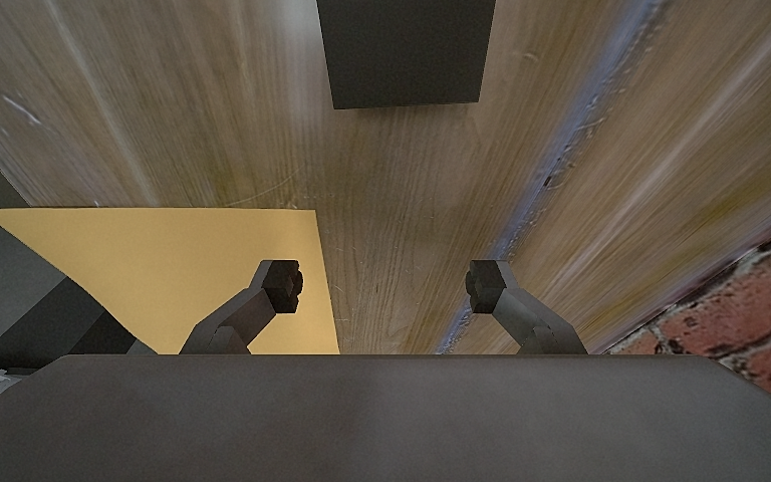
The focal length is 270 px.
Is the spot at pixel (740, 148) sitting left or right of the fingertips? Right.
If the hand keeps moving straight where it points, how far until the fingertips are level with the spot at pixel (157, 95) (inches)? 5.1 in.
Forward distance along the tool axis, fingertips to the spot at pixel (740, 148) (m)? 0.135 m.
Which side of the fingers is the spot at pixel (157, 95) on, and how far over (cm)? 16.3 cm to the left.
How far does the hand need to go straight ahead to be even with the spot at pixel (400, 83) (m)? 0.076 m.
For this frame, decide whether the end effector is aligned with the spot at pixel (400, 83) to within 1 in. No.
